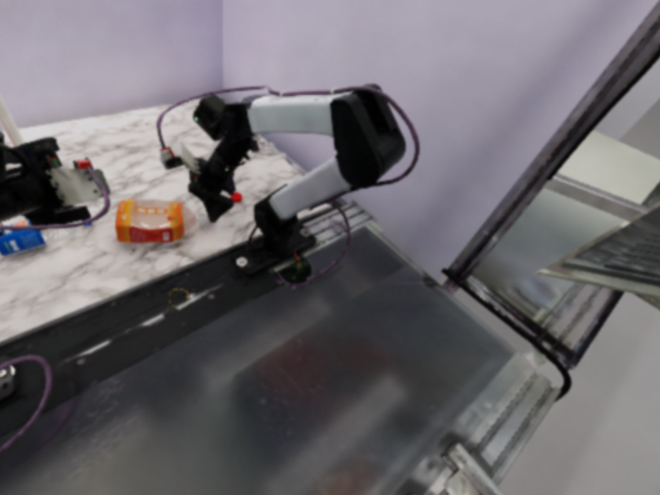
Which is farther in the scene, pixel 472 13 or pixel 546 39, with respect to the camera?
pixel 472 13

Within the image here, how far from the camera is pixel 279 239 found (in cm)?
68.3

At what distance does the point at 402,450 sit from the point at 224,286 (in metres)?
0.42

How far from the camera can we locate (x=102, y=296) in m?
0.58

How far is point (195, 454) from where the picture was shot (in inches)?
18.74

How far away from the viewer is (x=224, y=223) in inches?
30.77

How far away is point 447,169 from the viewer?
2.392 ft

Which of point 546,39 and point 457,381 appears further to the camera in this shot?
point 457,381

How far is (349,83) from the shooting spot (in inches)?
31.69

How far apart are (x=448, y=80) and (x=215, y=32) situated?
873 millimetres

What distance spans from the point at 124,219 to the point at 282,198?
0.34 metres

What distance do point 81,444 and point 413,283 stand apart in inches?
26.83

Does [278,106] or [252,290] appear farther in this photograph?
[252,290]

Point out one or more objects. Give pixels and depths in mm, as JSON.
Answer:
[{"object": "clear bottle", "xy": [136, 217], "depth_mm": 643}]

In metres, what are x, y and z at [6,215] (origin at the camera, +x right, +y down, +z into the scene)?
(-0.435, -0.043, 0.374)

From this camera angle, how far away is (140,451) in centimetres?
45.7

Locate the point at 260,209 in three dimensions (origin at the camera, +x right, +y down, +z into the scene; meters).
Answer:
(-0.148, -0.078, 0.642)

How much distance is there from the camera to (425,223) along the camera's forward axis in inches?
32.48
